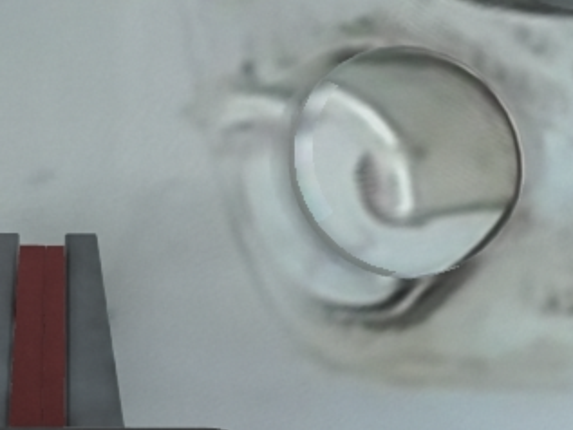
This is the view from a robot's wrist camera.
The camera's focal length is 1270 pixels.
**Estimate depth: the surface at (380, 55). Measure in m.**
Around 0.169 meters.

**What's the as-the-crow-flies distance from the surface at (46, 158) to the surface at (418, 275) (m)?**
Estimated: 0.050 meters.

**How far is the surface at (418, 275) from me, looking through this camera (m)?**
The surface at (418, 275) sits about 0.169 meters away.

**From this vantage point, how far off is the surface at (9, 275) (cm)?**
Depth: 13.0 centimeters.

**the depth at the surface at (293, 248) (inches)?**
Depth: 6.6 inches.

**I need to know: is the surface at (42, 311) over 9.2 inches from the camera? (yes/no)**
No.

